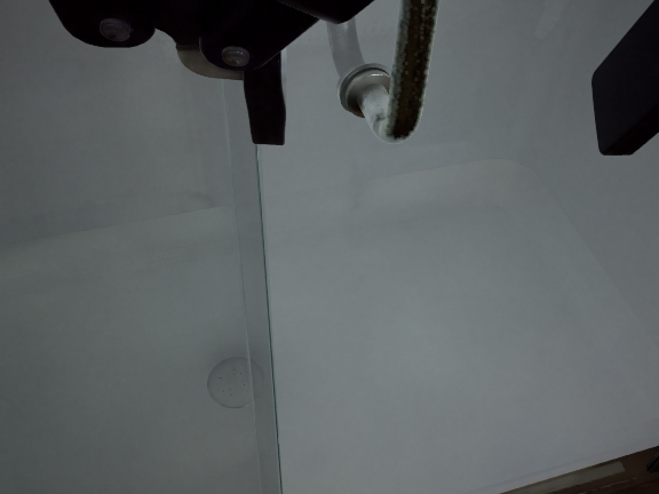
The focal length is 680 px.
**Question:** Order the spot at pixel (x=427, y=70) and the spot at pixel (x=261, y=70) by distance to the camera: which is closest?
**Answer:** Measured from the camera, the closer of the spot at pixel (x=427, y=70) and the spot at pixel (x=261, y=70) is the spot at pixel (x=261, y=70).

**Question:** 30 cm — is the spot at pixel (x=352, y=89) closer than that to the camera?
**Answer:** no

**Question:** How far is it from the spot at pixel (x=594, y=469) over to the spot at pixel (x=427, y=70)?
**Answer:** A string stretched from the spot at pixel (x=594, y=469) to the spot at pixel (x=427, y=70) would measure 111.3 cm.

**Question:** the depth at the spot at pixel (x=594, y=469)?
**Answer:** Seen from the camera, the spot at pixel (x=594, y=469) lies at a depth of 123.0 cm.

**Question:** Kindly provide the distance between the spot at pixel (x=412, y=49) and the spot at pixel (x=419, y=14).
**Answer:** The Euclidean distance from the spot at pixel (x=412, y=49) to the spot at pixel (x=419, y=14) measures 1.8 cm.

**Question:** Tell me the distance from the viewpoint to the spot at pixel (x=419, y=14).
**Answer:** From the lens, the spot at pixel (x=419, y=14) is about 30.1 cm away.

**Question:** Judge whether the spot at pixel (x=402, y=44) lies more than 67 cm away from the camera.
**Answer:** no

